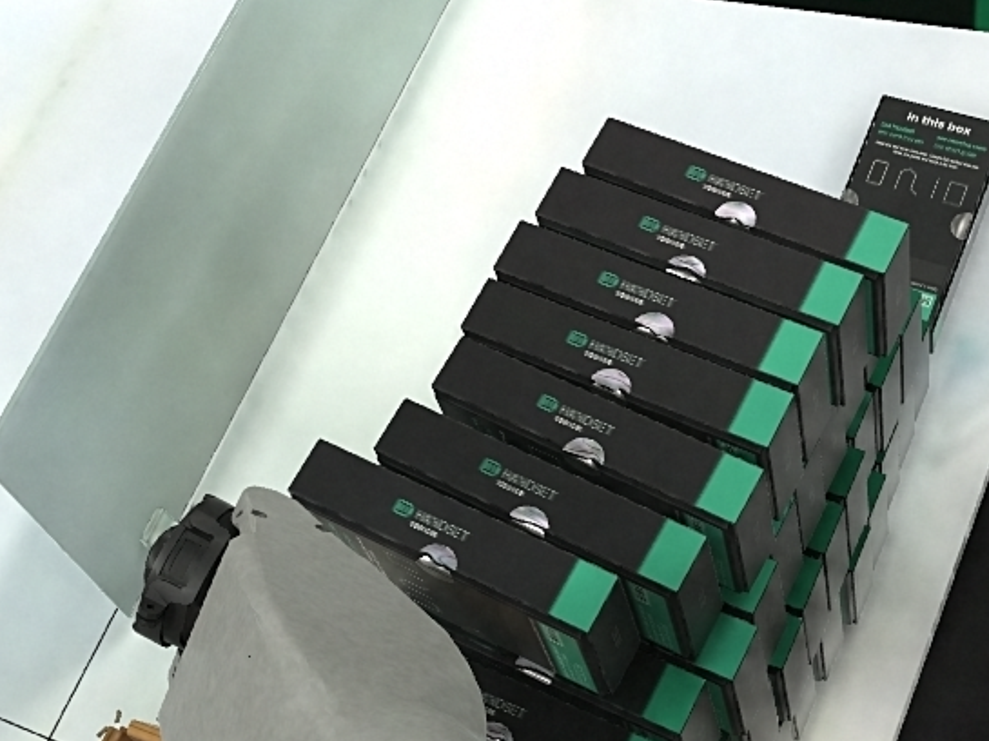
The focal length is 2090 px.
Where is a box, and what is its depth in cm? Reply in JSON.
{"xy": [559, 505], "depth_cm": 117.4}
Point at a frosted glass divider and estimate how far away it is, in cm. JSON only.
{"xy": [158, 369], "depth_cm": 158.1}
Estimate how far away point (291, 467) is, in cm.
170.4
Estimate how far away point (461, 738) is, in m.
0.722
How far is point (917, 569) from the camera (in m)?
1.566
